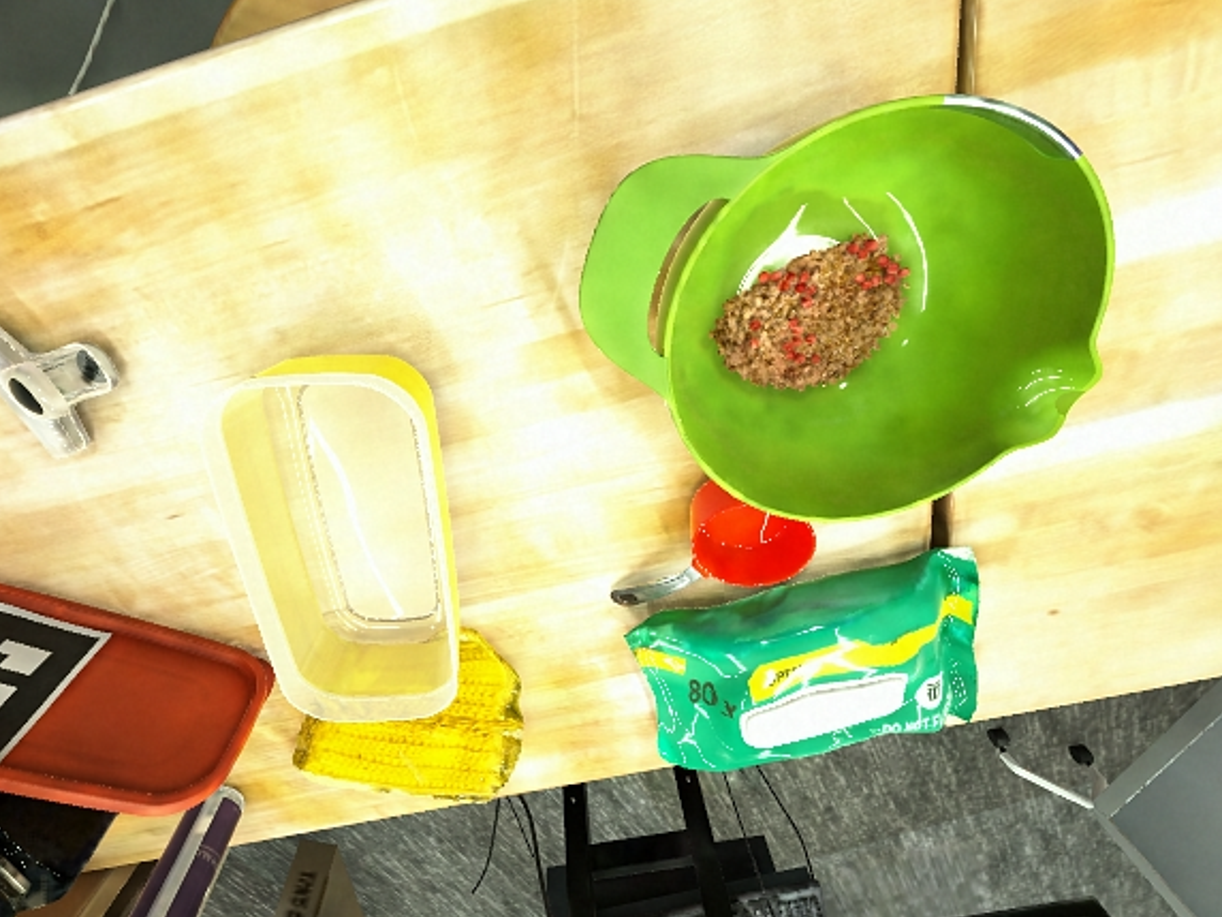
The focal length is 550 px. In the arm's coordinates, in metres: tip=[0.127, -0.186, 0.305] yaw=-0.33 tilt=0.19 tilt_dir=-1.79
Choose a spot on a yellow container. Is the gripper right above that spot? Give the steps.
Yellow container: at (364, 548)
Where the gripper would land: (533, 385)
Gap right in the image ≈ -0.120 m
Gap up in the image ≈ -0.118 m
Image right, in the arm's axes = (cos(yaw), sin(yaw)) = (cos(-0.33), sin(-0.33)) = (0.946, -0.324)
Image up, in the arm's axes = (-sin(yaw), cos(yaw)) = (0.324, 0.946)
Move = gap right × image right + gap up × image up = -0.120 × (0.946, -0.324) + (-0.118) × (0.324, 0.946) = (-0.152, -0.073) m
Target = tip + move = (0.127, -0.186) + (-0.152, -0.073) = (-0.025, -0.259) m
Length of the move = √((-0.152)² + (-0.073)²) = 0.169 m
Lined up (within 0.02 m)? 0.169 ≥ 0.02, so no
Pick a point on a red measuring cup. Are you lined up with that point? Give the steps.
Red measuring cup: at (740, 556)
Where the gripper would land: (533, 385)
Gap right in the image ≈ 0.141 m
Gap up in the image ≈ -0.123 m
Image right, in the arm's axes = (cos(yaw), sin(yaw)) = (cos(-0.33), sin(-0.33)) = (0.946, -0.324)
Image up, in the arm's axes = (-sin(yaw), cos(yaw)) = (0.324, 0.946)
Move = gap right × image right + gap up × image up = 0.141 × (0.946, -0.324) + (-0.123) × (0.324, 0.946) = (0.094, -0.162) m
Target = tip + move = (0.127, -0.186) + (0.094, -0.162) = (0.221, -0.348) m
Length of the move = √(0.094² + (-0.162)²) = 0.187 m
Lined up (within 0.02 m)? 0.187 ≥ 0.02, so no
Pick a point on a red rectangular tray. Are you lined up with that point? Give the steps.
Red rectangular tray: at (133, 687)
Where the gripper would land: (533, 385)
Gap right in the image ≈ -0.280 m
Gap up in the image ≈ -0.201 m
Image right, in the arm's axes = (cos(yaw), sin(yaw)) = (cos(-0.33), sin(-0.33)) = (0.946, -0.324)
Image up, in the arm's axes = (-sin(yaw), cos(yaw)) = (0.324, 0.946)
Move = gap right × image right + gap up × image up = -0.280 × (0.946, -0.324) + (-0.201) × (0.324, 0.946) = (-0.330, -0.099) m
Target = tip + move = (0.127, -0.186) + (-0.330, -0.099) = (-0.203, -0.285) m
Length of the move = √((-0.330)² + (-0.099)²) = 0.345 m
Lined up (within 0.02 m)? 0.345 ≥ 0.02, so no
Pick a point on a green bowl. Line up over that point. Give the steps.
Green bowl: at (913, 437)
Where the gripper would land: (533, 385)
Gap right in the image ≈ 0.207 m
Gap up in the image ≈ -0.013 m
Image right, in the arm's axes = (cos(yaw), sin(yaw)) = (cos(-0.33), sin(-0.33)) = (0.946, -0.324)
Image up, in the arm's axes = (-sin(yaw), cos(yaw)) = (0.324, 0.946)
Move = gap right × image right + gap up × image up = 0.207 × (0.946, -0.324) + (-0.013) × (0.324, 0.946) = (0.192, -0.079) m
Target = tip + move = (0.127, -0.186) + (0.192, -0.079) = (0.319, -0.265) m
Length of the move = √(0.192² + (-0.079)²) = 0.208 m
Lined up to begin with (within 0.02 m)? 0.208 ≥ 0.02, so no
